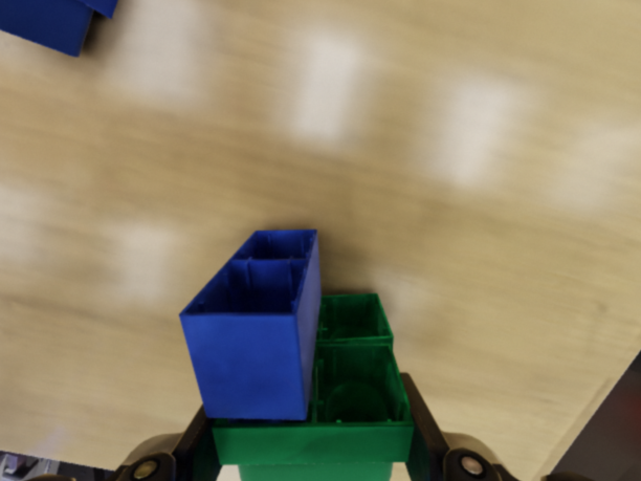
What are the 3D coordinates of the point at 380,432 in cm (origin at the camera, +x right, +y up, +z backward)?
(1.9, -5.8, -8.3)

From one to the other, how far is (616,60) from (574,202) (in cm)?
6.3

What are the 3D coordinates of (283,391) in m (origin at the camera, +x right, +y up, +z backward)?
(-0.010, -0.042, -0.075)

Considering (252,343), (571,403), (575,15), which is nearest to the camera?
(252,343)

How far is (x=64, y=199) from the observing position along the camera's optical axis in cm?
12.7

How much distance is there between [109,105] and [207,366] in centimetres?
12.3

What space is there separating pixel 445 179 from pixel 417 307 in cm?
7.3

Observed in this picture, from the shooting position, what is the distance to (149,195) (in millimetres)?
125

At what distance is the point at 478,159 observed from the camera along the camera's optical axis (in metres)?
0.115

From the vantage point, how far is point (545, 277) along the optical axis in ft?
0.446

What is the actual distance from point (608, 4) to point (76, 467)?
1.799 feet

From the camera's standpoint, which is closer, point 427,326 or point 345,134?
point 345,134

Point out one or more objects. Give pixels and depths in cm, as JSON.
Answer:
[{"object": "blue toy brick", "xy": [260, 294], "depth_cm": 10.1}, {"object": "green toy brick", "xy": [278, 456], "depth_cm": 8.8}]

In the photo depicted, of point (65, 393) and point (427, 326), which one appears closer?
point (427, 326)

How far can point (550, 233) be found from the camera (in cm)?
12.7

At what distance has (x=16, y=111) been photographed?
0.369 feet

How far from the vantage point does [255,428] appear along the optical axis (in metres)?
0.082

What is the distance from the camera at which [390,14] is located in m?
0.094
